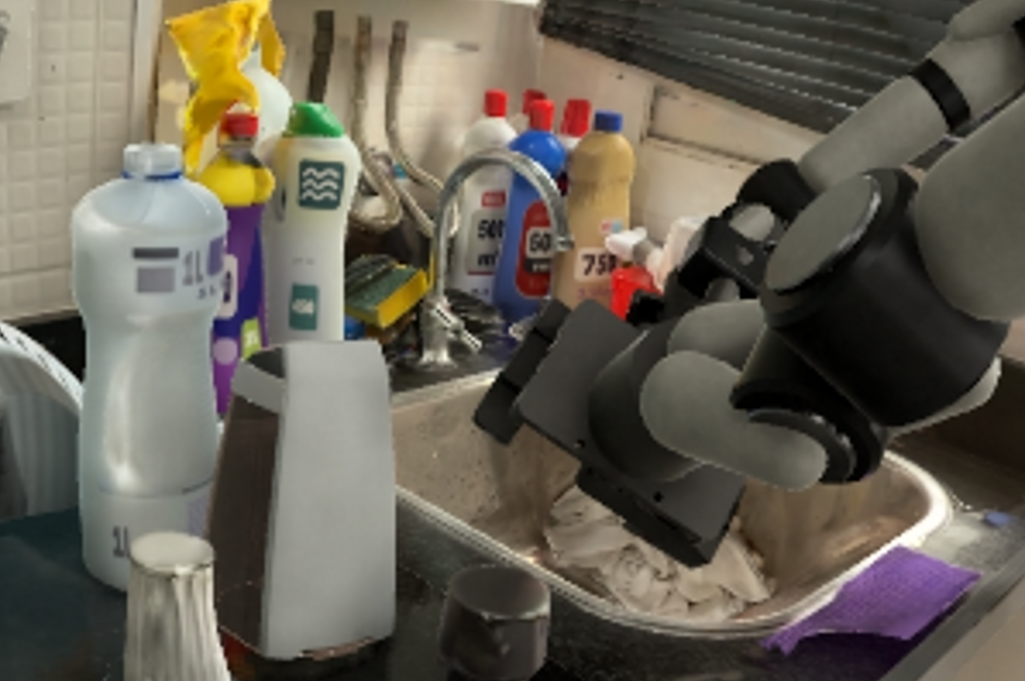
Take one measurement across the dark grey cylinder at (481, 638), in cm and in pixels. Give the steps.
Physical size: about 5.5 cm
Edge pixels: (436, 634), (546, 644)
Size in pixels = sqrt((546 - 436)^2 + (644 - 634)^2) = 110 px
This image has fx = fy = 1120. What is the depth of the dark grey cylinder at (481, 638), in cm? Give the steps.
Depth = focal length * physical size / size in pixels = 1120 * 5.5 / 110 = 56.0 cm
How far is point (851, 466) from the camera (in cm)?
36.8
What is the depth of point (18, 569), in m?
0.62
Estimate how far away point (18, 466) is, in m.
0.62
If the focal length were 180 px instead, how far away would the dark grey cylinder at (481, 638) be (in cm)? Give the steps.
Depth = focal length * physical size / size in pixels = 180 * 5.5 / 110 = 9.0 cm
